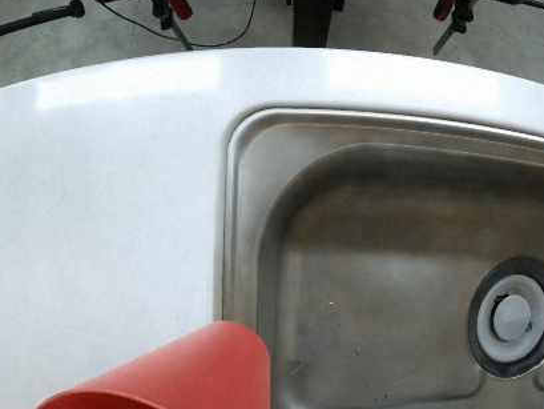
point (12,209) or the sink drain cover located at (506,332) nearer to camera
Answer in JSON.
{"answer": "point (12,209)"}

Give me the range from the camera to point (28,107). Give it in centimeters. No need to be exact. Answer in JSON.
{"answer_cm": 33}

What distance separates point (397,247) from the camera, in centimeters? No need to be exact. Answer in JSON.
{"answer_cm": 48}

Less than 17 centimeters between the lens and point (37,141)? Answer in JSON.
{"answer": false}

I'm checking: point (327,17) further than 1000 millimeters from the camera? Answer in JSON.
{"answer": false}

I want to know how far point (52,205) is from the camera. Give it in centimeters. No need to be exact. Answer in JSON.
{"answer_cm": 31}

